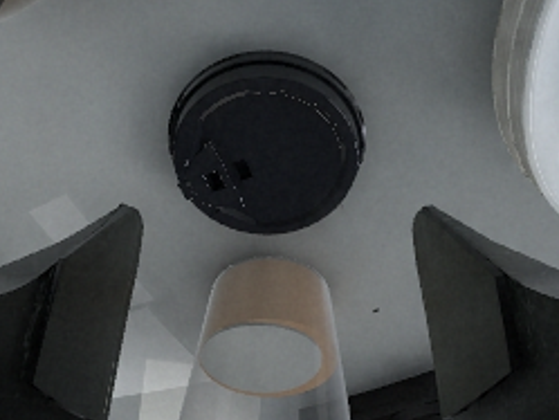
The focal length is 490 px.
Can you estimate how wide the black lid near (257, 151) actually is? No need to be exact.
My estimate is 9 cm.
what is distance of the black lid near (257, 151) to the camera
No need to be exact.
21 cm.
